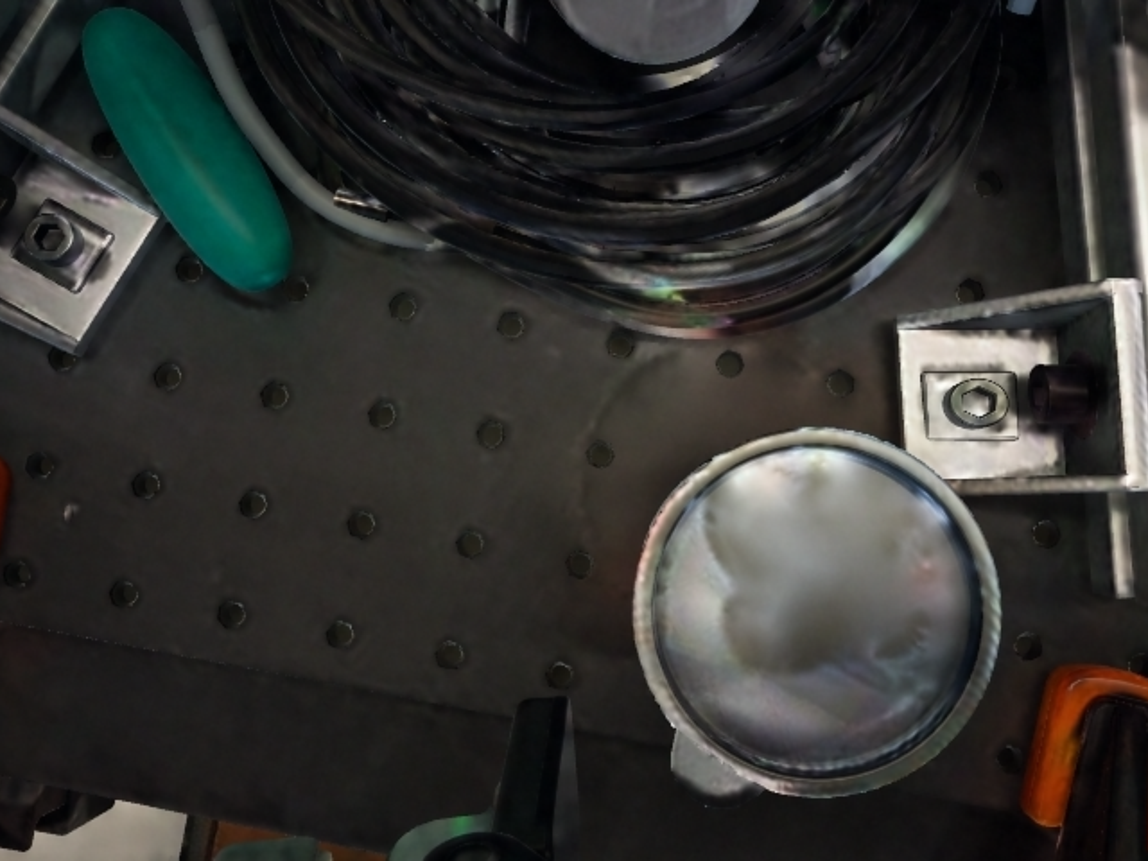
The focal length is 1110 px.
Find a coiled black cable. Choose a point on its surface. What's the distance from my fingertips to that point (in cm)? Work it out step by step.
Where the fingertips would meet: at (859, 700), depth ≈ 16.8 cm
Coiled black cable: at (409, 131), depth ≈ 23.2 cm
Forward = object depth - fingertip depth = 23.2 - 16.8 = 6.4 cm
Right of the fingertips ≈ -8.0 cm
Down from the fingertips ≈ -10.3 cm
Total distance = sqrt(forward^2 + right^2 + down^2) = sqrt(6.4^2 + (-8.0)^2 + (-10.3)^2) = 14.5 cm
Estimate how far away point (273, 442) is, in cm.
25.5
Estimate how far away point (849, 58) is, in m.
0.220
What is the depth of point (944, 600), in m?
0.200
